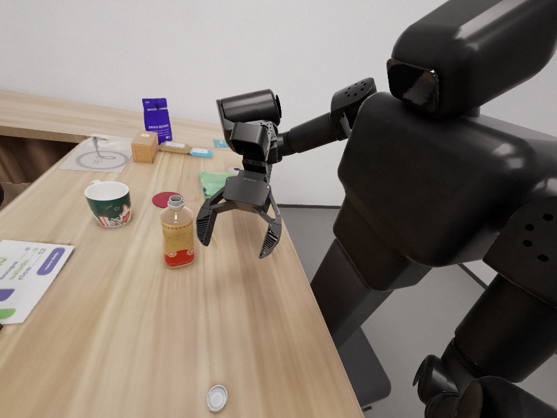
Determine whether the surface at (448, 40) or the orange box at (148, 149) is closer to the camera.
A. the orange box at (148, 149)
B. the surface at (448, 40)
B
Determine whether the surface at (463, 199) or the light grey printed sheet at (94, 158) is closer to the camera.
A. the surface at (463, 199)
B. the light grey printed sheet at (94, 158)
A
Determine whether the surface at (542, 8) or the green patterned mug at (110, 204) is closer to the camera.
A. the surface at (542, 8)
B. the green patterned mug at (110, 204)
A
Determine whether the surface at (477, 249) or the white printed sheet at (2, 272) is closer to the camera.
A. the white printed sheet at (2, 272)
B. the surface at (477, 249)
B
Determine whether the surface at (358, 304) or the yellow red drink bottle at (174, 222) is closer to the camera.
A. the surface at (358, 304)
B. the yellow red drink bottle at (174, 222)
B
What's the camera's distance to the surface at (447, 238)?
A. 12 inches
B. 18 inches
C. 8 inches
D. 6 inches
A
